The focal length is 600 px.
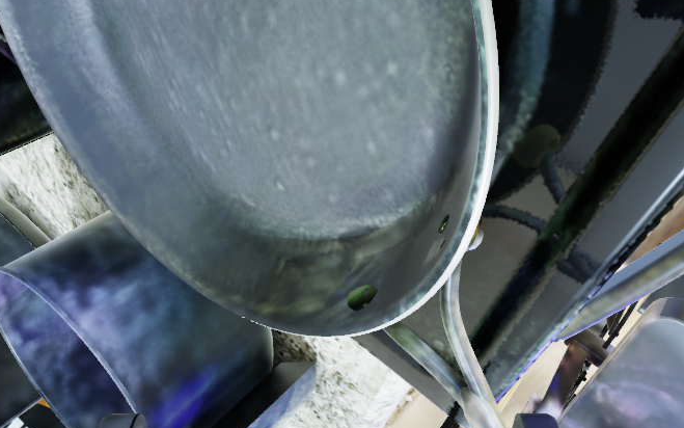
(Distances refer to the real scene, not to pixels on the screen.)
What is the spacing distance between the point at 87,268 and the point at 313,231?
0.705 ft

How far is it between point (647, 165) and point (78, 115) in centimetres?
29.1

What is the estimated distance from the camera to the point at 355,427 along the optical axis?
522 mm

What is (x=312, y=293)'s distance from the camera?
29.7cm

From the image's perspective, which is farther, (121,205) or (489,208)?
(121,205)

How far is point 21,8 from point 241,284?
0.599ft

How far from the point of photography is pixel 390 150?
0.253 meters

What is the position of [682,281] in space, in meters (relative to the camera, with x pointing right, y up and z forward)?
(0.651, -0.128, 1.145)

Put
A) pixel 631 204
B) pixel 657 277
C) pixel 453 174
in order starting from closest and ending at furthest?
pixel 631 204 < pixel 453 174 < pixel 657 277

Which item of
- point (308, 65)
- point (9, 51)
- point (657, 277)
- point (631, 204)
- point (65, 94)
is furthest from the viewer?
point (9, 51)

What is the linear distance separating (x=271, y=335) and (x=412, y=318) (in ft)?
0.720

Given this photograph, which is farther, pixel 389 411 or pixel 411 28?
pixel 389 411

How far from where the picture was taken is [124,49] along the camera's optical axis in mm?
334

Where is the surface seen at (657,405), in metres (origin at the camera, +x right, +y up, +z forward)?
(0.241, -0.146, 0.457)

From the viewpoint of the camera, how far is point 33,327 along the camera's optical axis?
0.564 m

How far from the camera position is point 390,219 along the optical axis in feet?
0.892

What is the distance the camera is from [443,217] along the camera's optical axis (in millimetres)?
230

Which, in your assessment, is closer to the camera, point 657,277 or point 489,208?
point 489,208

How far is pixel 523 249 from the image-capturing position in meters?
0.257

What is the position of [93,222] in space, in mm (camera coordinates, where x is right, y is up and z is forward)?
(-202, -7, 496)

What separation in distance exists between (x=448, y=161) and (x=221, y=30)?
0.124 meters

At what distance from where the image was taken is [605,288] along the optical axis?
33.3 centimetres

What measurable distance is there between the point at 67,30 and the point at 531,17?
0.816 feet
